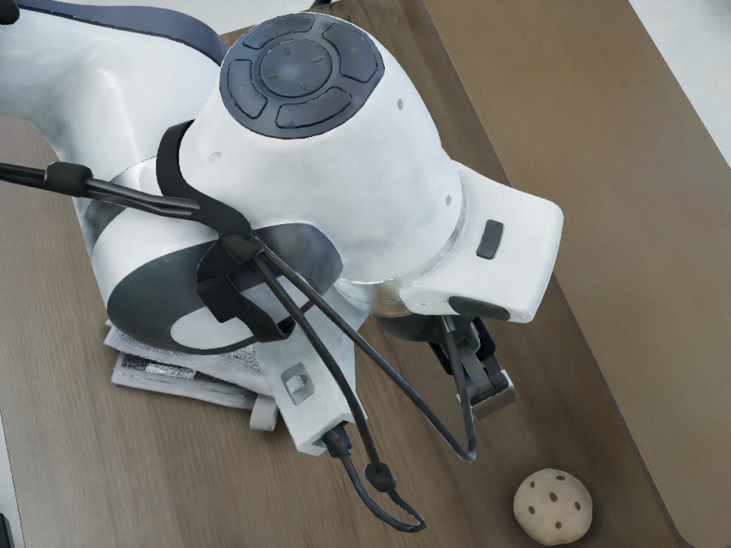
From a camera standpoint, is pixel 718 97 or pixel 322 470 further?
pixel 718 97

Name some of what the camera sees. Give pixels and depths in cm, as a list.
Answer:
- beige toy (567, 503): 86.7 cm

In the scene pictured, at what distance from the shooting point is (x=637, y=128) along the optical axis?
91.6 centimetres

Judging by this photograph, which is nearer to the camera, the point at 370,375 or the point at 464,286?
the point at 464,286

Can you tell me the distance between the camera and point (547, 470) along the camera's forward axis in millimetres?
890

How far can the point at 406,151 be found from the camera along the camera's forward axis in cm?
57.9

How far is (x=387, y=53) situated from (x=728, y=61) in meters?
1.567

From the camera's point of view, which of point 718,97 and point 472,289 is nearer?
point 472,289

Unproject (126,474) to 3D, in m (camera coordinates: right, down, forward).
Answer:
(-0.173, 0.146, 0.944)

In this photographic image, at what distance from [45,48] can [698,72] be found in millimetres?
1571

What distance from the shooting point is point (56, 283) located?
40.95 inches

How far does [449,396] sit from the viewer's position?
95.6cm

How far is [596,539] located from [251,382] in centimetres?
27.0

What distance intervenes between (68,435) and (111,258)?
1.334 ft

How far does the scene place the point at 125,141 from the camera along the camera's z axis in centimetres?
60.8

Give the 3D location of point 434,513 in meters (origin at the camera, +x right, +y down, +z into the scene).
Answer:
(0.048, 0.168, 0.907)

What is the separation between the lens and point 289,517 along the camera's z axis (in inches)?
36.02

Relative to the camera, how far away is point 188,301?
1.915 ft
